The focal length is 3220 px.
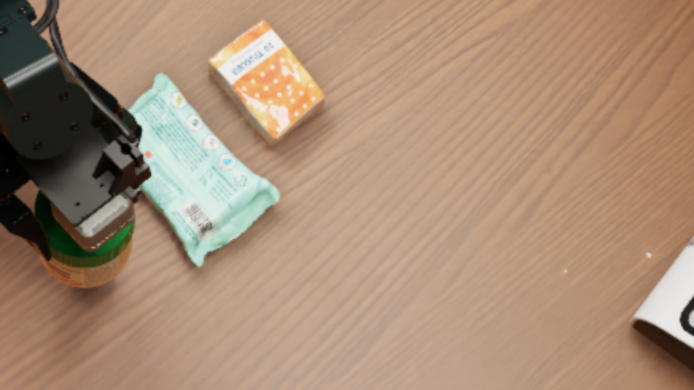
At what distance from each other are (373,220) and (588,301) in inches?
6.41

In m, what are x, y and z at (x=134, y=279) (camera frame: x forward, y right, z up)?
(2.265, -0.149, -0.059)

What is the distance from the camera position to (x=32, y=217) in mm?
2092

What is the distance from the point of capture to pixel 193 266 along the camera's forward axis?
2271mm

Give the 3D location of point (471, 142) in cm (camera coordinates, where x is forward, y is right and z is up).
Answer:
(231.1, 9.0, 3.8)

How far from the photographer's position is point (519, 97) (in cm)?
232.3

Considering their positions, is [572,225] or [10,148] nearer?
[10,148]

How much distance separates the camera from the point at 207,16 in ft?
7.609

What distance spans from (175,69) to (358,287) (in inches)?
8.08

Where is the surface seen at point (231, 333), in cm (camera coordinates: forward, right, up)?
(226.1, -8.1, -9.7)

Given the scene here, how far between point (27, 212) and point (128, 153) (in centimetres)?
8.8

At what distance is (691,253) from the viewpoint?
224.9cm

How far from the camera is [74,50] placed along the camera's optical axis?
90.73 inches

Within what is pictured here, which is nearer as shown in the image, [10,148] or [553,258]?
[10,148]

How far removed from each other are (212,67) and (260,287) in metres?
0.160

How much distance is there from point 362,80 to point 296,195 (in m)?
0.098

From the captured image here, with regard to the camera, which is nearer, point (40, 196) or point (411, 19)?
point (40, 196)

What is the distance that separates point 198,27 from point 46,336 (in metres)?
0.251

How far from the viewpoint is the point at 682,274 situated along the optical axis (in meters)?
2.241

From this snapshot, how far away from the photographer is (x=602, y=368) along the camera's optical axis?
2.277 metres

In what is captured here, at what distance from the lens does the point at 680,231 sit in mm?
2307
